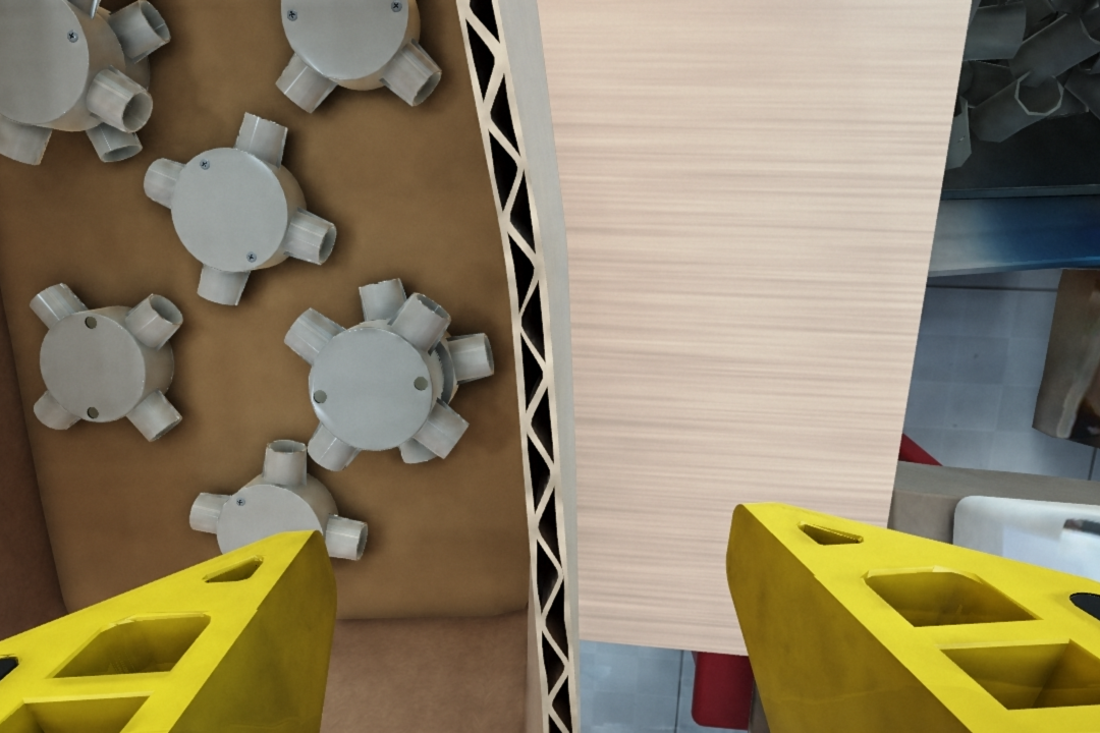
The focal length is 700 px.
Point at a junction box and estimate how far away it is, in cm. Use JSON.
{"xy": [378, 391], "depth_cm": 34.1}
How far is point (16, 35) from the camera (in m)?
0.324
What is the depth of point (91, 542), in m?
0.441
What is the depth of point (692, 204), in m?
0.370
